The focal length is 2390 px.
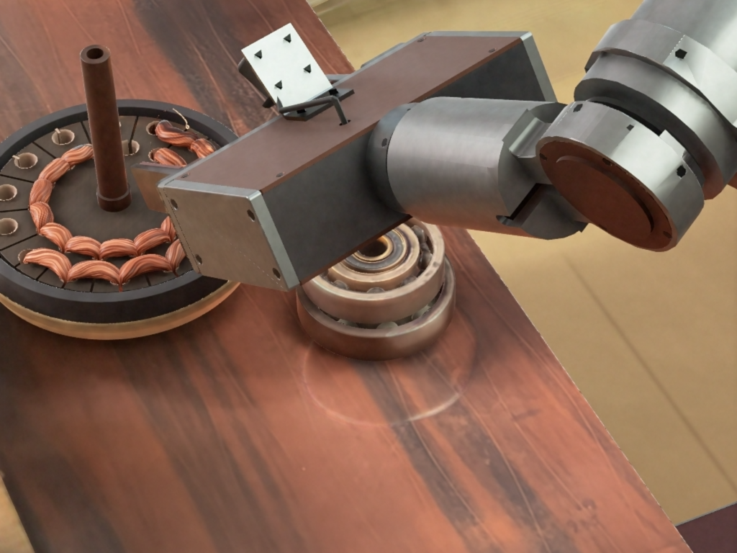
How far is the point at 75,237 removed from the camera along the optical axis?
119.5cm

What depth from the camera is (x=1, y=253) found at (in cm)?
119.6

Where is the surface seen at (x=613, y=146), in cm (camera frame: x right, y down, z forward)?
(8.6, -4.6, 83.9)

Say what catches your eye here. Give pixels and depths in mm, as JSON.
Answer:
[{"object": "open fan housing", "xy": [156, 317], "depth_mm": 1178}]

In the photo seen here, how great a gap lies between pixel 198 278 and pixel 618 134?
1.252ft

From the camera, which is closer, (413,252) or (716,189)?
(716,189)

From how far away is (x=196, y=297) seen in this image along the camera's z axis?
3.886 ft

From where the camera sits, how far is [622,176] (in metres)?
0.84

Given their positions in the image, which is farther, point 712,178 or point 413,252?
point 413,252

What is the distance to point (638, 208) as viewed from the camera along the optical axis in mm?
850

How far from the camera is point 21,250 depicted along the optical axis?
1.20 m

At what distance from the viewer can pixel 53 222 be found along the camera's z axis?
1211 millimetres

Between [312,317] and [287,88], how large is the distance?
186 millimetres

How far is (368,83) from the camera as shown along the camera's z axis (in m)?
1.04

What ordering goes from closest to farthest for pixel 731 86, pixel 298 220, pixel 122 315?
pixel 731 86 → pixel 298 220 → pixel 122 315

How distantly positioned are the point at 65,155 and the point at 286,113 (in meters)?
0.24

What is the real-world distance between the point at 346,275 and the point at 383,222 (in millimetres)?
206

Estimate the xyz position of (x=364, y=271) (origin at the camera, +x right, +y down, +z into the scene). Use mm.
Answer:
(-2, -3, 1188)
